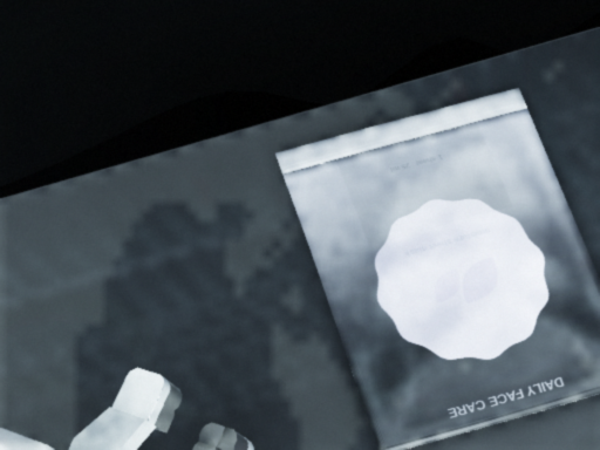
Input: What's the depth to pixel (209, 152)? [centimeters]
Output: 113.6 cm
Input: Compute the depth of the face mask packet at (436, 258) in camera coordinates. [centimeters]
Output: 110.7 cm
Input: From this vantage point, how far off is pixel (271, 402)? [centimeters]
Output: 107.9 cm
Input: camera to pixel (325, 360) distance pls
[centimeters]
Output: 108.9 cm
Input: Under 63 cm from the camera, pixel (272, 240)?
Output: No
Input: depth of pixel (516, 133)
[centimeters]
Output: 114.2 cm
